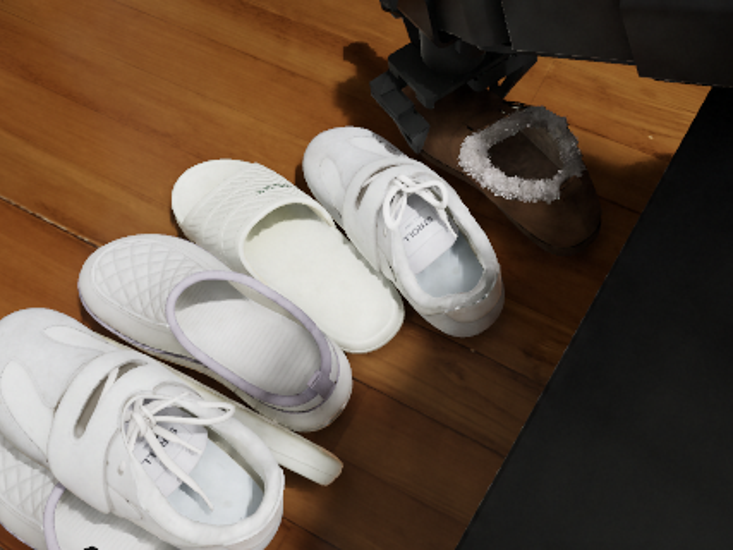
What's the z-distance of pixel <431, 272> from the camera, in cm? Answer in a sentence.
Measured from the camera, pixel <431, 272> is 74.7 cm away.
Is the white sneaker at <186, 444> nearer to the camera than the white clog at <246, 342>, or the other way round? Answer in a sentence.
Of the white clog at <246, 342> and the white sneaker at <186, 444>, nearest the camera position is the white sneaker.
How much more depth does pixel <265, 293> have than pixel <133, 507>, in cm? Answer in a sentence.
With pixel <133, 507> set to zero depth, pixel <265, 293> sits at 14.9 cm.
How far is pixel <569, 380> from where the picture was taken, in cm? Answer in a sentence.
Along the camera's viewing axis, pixel <569, 380> is 46.4 cm out.
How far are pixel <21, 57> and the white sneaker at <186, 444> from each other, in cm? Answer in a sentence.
The distance from pixel <21, 57> to the white sneaker at <186, 444> is 57.4 cm.
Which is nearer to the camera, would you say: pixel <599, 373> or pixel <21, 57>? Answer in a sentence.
Comparing pixel <599, 373> with pixel <21, 57>, the nearer to the camera is pixel <599, 373>.
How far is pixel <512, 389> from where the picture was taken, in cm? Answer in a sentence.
From the viewpoint of this photo, pixel <512, 389> is 71.5 cm away.
